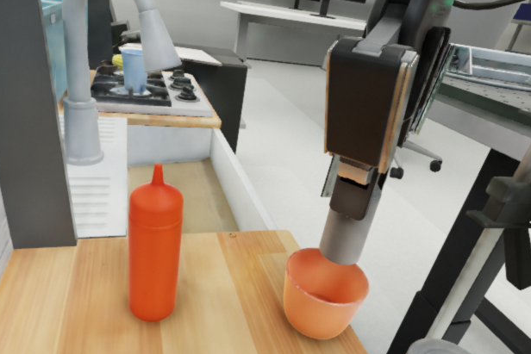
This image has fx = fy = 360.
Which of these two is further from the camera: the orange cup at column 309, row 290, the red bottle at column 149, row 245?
orange cup
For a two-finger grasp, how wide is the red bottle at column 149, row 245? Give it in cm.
3.2
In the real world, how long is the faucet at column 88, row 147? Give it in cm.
7.4
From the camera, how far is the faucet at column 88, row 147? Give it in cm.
42.0
